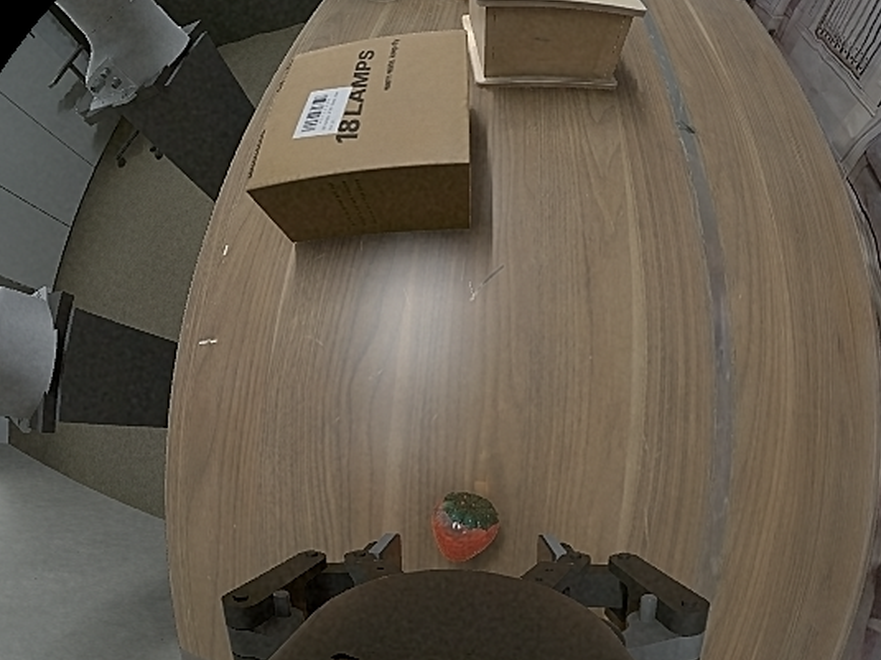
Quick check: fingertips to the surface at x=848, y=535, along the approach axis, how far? around 90 mm
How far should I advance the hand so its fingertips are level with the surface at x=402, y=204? around 44 mm
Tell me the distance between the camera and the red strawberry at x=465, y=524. around 225 mm
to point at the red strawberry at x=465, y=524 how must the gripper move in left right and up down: 3 mm to the left; 5 mm up
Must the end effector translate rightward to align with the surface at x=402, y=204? nope
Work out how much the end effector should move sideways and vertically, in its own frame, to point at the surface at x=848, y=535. 401 mm to the right; 68 mm down
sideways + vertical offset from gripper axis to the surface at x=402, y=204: 48 mm to the left; 216 mm up
